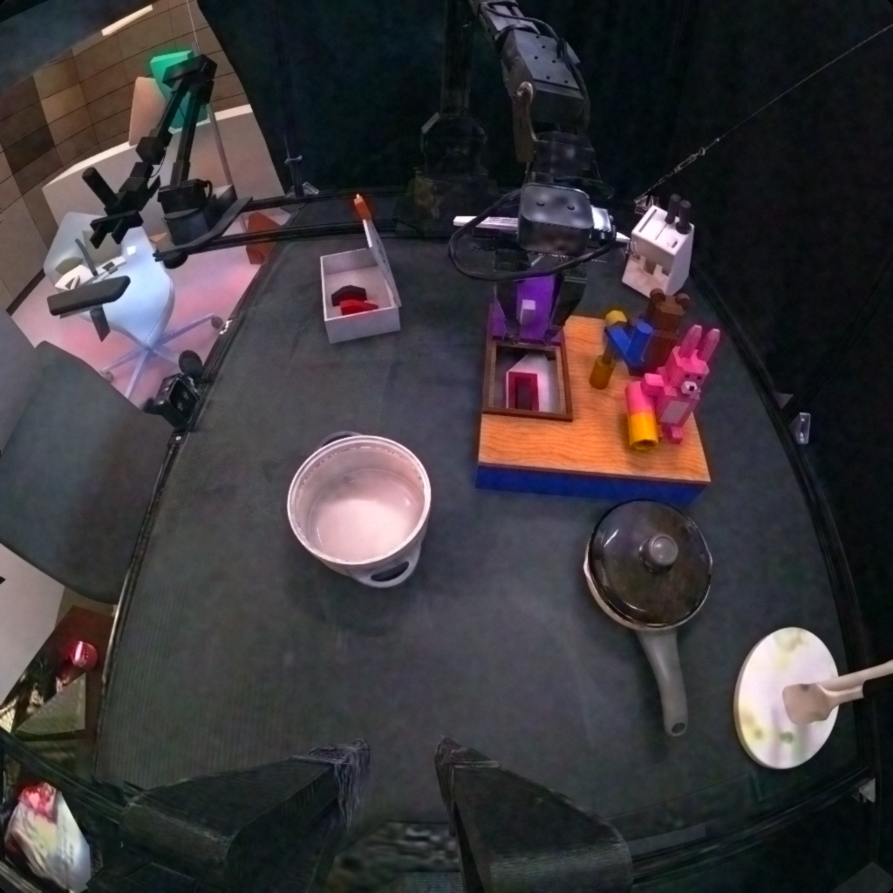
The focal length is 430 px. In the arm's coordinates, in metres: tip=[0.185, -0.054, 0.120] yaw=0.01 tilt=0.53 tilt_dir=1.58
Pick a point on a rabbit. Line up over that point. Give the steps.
Rabbit: pixel (667, 407)
Going straight down, the gripper lands at: (429, 725)
Error right in the image ≈ 0.209 m
Error up in the image ≈ 0.243 m
Image right, in the arm's axes = (cos(yaw), sin(yaw)) = (cos(0.01), sin(0.01)) = (1.000, 0.010)
Image up, in the arm's axes = (-sin(yaw), cos(yaw)) = (-0.010, 1.000)
Move = error right * image right + error up * image up = 0.209 * (1.000, 0.010) + 0.243 * (-0.010, 1.000) = (0.207, 0.245) m
New position = tip + move = (0.185, -0.054) + (0.207, 0.245) = (0.392, 0.191) m
Distance to move = sqrt(0.207^2 + 0.245^2) = 0.321 m
Lined up to begin with (within 0.02 m)? 0.321 >= 0.02, so no
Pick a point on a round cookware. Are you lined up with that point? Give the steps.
Round cookware: pixel (662, 553)
Going straight down, the gripper lands at: (429, 725)
Error right in the image ≈ 0.179 m
Error up in the image ≈ 0.116 m
Image right, in the arm's axes = (cos(yaw), sin(yaw)) = (cos(0.01), sin(0.01)) = (1.000, 0.010)
Image up, in the arm's axes = (-sin(yaw), cos(yaw)) = (-0.010, 1.000)
Move = error right * image right + error up * image up = 0.179 * (1.000, 0.010) + 0.116 * (-0.010, 1.000) = (0.178, 0.118) m
New position = tip + move = (0.185, -0.054) + (0.178, 0.118) = (0.363, 0.064) m
Distance to move = sqrt(0.178^2 + 0.118^2) = 0.214 m
Lined up (within 0.02 m)? 0.214 >= 0.02, so no
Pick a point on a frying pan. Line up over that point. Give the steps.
Frying pan: pixel (672, 688)
Going straight down, the gripper lands at: (429, 725)
Error right in the image ≈ 0.181 m
Error up in the image ≈ 0.012 m
Image right, in the arm's axes = (cos(yaw), sin(yaw)) = (cos(0.01), sin(0.01)) = (1.000, 0.010)
Image up, in the arm's axes = (-sin(yaw), cos(yaw)) = (-0.010, 1.000)
Move = error right * image right + error up * image up = 0.181 * (1.000, 0.010) + 0.012 * (-0.010, 1.000) = (0.181, 0.014) m
New position = tip + move = (0.185, -0.054) + (0.181, 0.014) = (0.366, -0.040) m
Distance to move = sqrt(0.181^2 + 0.014^2) = 0.182 m
Lined up to begin with (within 0.02 m)? 0.182 >= 0.02, so no
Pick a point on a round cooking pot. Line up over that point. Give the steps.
Round cooking pot: pixel (374, 504)
Going straight down, the gripper lands at: (429, 725)
Error right in the image ≈ -0.053 m
Error up in the image ≈ 0.191 m
Image right, in the arm's axes = (cos(yaw), sin(yaw)) = (cos(0.01), sin(0.01)) = (1.000, 0.010)
Image up, in the arm's axes = (-sin(yaw), cos(yaw)) = (-0.010, 1.000)
Move = error right * image right + error up * image up = -0.053 * (1.000, 0.010) + 0.191 * (-0.010, 1.000) = (-0.055, 0.190) m
New position = tip + move = (0.185, -0.054) + (-0.055, 0.190) = (0.130, 0.136) m
Distance to move = sqrt((-0.055)^2 + 0.190^2) = 0.198 m
Lined up to begin with (within 0.02 m)? 0.198 >= 0.02, so no
